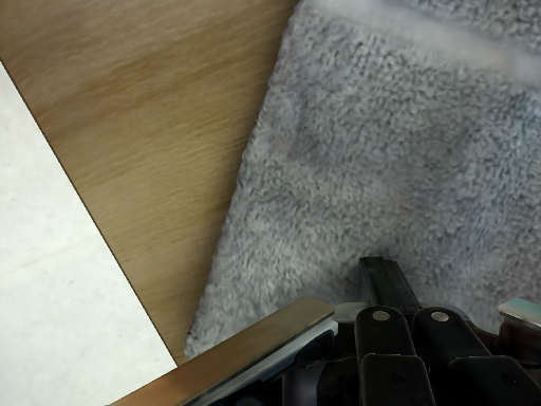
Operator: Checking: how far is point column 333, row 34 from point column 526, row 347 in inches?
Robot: 4 inches
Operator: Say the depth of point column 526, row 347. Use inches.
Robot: 4 inches
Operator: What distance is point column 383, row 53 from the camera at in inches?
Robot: 6 inches
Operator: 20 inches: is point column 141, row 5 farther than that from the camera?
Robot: no
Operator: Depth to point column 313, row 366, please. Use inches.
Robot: 4 inches
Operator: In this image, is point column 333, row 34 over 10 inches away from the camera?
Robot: no
